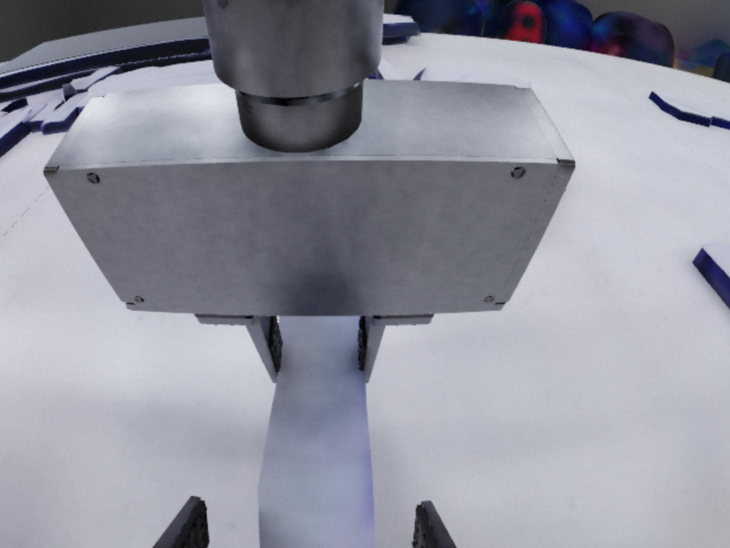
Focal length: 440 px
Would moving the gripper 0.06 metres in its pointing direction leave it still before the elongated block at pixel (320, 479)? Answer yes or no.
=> No.
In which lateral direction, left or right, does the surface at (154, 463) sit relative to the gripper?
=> Measured against the claw, the surface at (154, 463) lies left.
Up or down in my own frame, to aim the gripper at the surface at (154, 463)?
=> For pointing at the surface at (154, 463), the required vertical shift in the gripper's own frame is down.
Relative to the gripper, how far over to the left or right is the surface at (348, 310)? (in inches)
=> To be in line with the surface at (348, 310), the fingertips should slide 0.6 inches right.
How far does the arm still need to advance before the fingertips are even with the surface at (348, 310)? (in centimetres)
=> The gripper's remaining advance to be level with the surface at (348, 310) is 2.1 centimetres.
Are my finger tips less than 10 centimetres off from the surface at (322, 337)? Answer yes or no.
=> No.
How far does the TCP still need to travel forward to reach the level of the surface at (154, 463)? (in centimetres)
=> The along-axis distance from the fingertips to the surface at (154, 463) works out to 13.8 centimetres.
